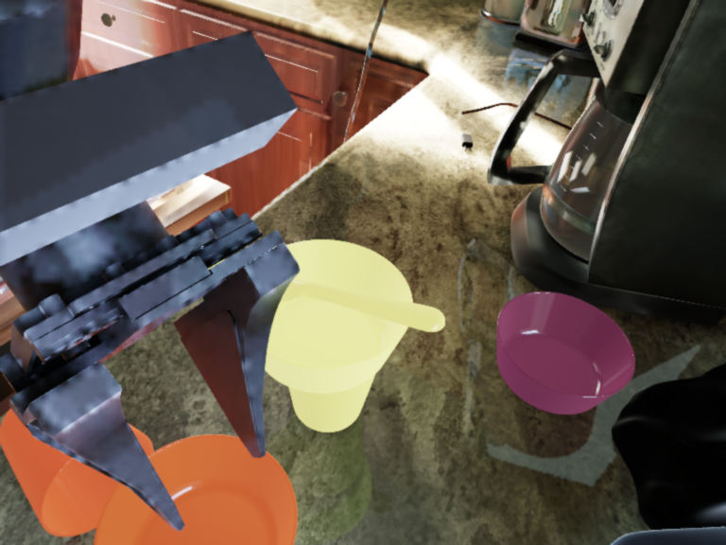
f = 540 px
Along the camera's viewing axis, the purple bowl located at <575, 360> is 20.3 inches out.
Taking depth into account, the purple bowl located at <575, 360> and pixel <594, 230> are 5.3 inches apart.
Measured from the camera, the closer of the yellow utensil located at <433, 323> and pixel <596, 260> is the yellow utensil located at <433, 323>.
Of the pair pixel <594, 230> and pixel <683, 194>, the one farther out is pixel <594, 230>.
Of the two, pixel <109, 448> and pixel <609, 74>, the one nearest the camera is pixel <109, 448>.
